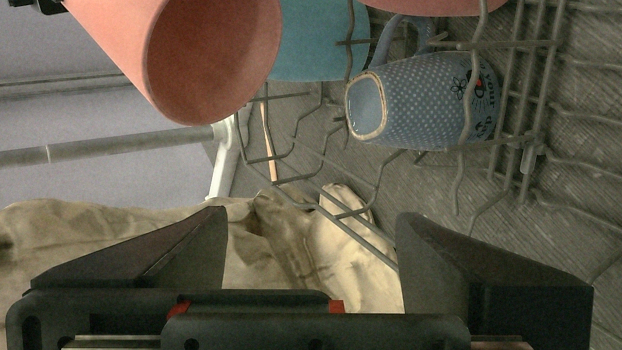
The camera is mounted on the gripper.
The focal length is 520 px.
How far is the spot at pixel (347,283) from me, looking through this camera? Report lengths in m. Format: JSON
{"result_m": 0.488}

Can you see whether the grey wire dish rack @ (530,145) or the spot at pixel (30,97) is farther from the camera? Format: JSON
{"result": "spot at pixel (30,97)"}

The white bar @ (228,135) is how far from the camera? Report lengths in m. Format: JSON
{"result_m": 0.732}

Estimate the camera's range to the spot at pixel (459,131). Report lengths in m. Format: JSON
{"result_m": 0.337}

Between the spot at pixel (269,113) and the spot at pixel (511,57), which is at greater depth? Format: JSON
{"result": "spot at pixel (269,113)"}

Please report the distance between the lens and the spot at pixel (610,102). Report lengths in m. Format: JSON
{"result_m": 0.292}

